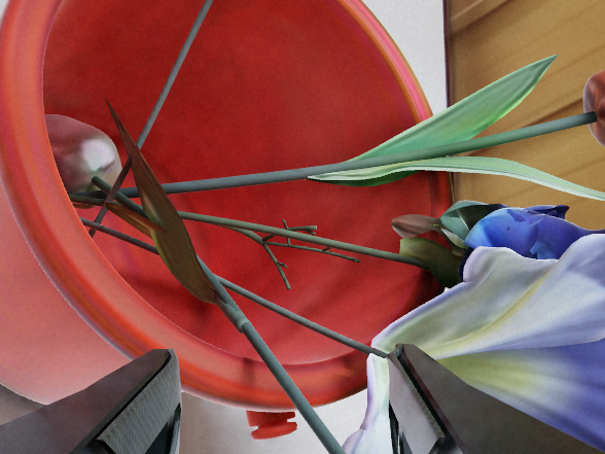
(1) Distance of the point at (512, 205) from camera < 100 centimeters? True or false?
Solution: True
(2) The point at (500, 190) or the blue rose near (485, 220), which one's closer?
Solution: blue rose near (485, 220)
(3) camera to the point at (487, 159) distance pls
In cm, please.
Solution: 38.1
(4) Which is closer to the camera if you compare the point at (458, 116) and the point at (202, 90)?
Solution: point at (458, 116)
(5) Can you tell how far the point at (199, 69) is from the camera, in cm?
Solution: 43.5
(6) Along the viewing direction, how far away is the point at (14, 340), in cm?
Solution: 36.0
